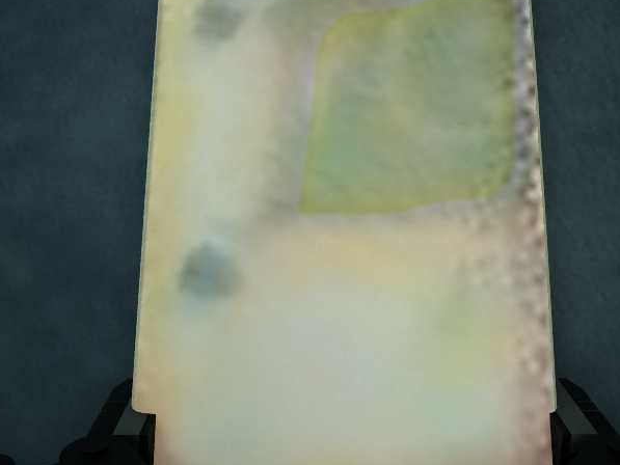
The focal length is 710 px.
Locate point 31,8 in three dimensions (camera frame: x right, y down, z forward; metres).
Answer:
(-0.082, -0.066, 0.209)

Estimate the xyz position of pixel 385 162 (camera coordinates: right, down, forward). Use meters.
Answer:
(0.016, -0.015, 0.151)

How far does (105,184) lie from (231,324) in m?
0.076

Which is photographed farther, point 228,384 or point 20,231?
point 20,231

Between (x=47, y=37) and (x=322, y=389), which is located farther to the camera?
(x=47, y=37)

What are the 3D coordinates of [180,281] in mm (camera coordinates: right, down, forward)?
(-27, 10, 146)

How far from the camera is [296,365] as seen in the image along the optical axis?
14.2 centimetres

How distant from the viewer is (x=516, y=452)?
0.139 metres

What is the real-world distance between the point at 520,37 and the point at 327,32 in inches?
1.67

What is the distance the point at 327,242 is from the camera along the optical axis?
0.148 m

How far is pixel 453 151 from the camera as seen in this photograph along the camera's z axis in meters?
0.153

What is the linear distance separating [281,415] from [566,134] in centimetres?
11.7

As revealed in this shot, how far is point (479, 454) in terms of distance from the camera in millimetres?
139

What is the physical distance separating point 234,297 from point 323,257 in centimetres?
2.0

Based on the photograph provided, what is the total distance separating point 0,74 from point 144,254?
0.305 ft

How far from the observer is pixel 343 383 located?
0.465 feet

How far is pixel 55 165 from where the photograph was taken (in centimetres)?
20.0

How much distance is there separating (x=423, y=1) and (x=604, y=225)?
82mm

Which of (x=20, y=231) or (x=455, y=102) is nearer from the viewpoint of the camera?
(x=455, y=102)

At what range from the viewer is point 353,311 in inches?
5.69

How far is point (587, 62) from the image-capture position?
0.205 meters
